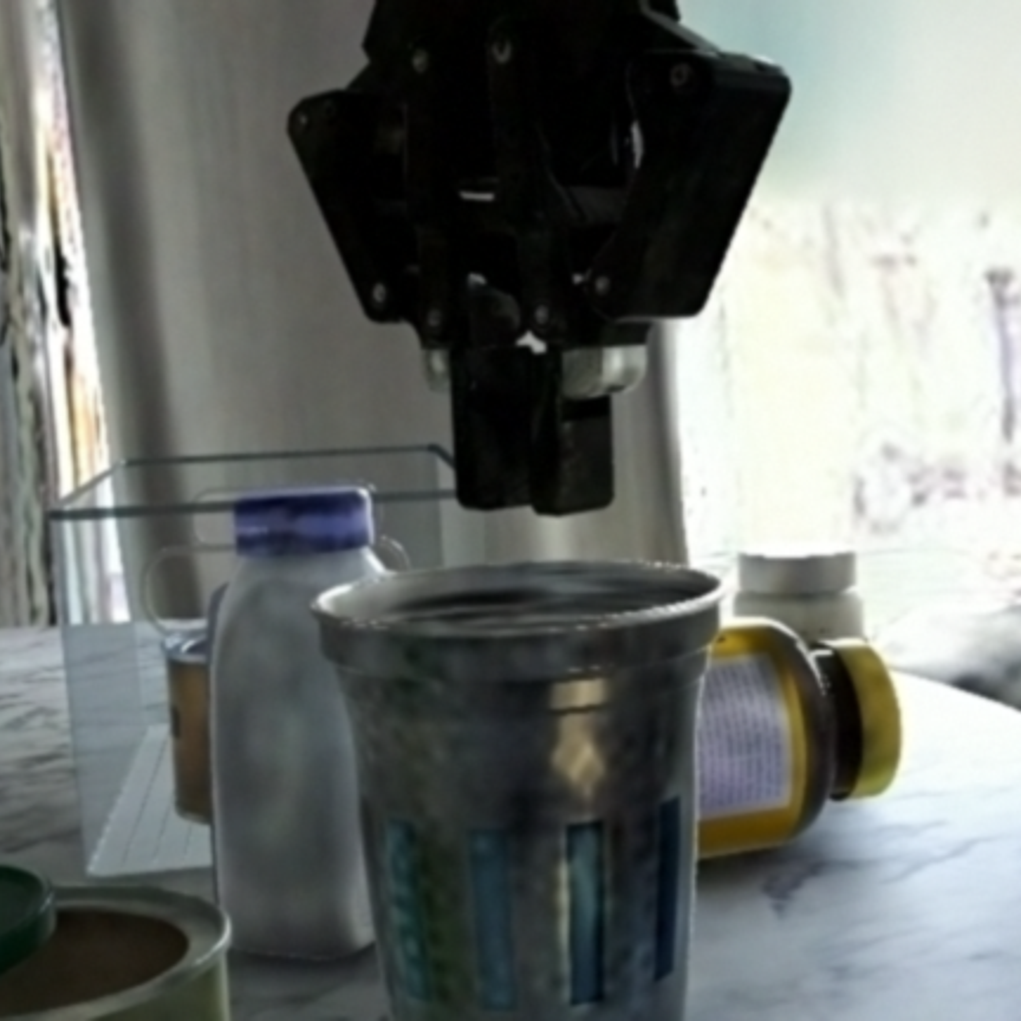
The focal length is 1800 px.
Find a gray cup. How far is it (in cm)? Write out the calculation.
Location: (514, 700)
Opposite edges: (356, 790), (696, 790)
Span in pixels = 696 − 356 = 340 px
Physical span ≈ 7.6 cm
Depth = focal length × physical span ÷ span in pixels = 1800 × 7.6 ÷ 340 = 40.2 cm
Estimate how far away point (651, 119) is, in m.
0.365
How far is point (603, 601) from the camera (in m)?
0.460
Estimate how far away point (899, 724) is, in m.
0.619
